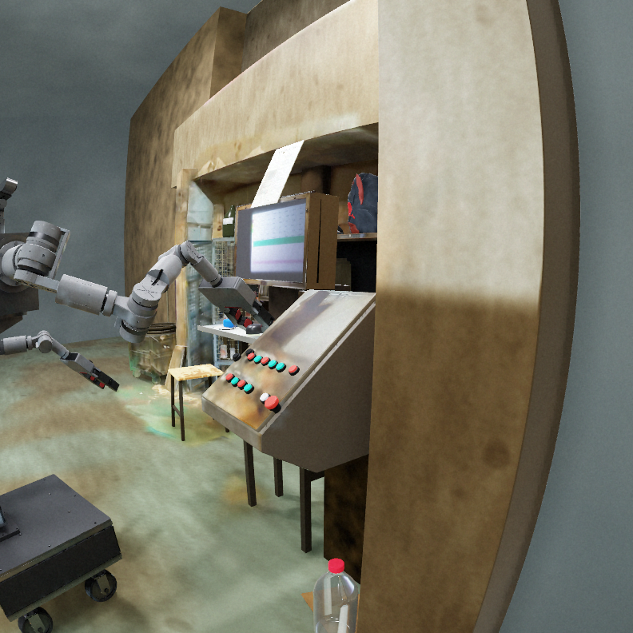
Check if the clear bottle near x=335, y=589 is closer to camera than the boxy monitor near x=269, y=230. yep
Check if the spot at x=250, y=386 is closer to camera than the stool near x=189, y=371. yep
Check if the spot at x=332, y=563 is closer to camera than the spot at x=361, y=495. yep
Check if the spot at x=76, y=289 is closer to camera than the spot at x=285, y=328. yep
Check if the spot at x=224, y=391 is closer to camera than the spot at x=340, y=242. yep
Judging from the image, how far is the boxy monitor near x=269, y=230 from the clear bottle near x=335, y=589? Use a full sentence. Between the boxy monitor near x=269, y=230 and the clear bottle near x=335, y=589, the distance is 52.7 inches.
